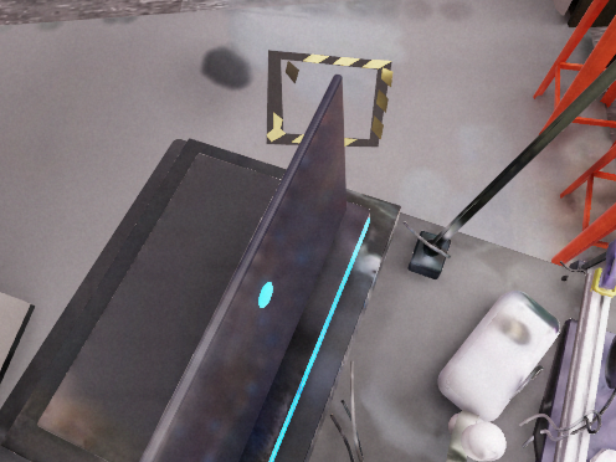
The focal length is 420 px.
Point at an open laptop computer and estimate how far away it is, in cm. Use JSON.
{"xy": [217, 357], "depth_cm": 29.2}
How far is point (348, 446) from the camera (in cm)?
49.0
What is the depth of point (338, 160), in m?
0.433
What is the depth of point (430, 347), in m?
0.630
